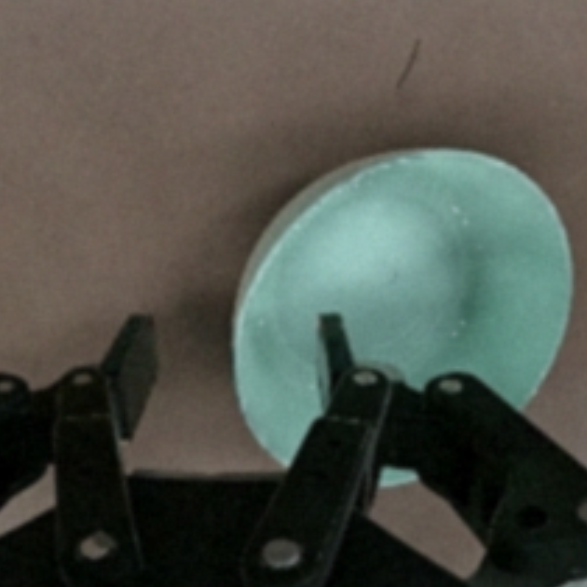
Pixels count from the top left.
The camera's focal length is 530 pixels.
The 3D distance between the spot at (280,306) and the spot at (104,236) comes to seven centimetres.
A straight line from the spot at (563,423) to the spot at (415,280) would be fifteen centimetres long.
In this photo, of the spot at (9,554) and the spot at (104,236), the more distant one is the spot at (104,236).
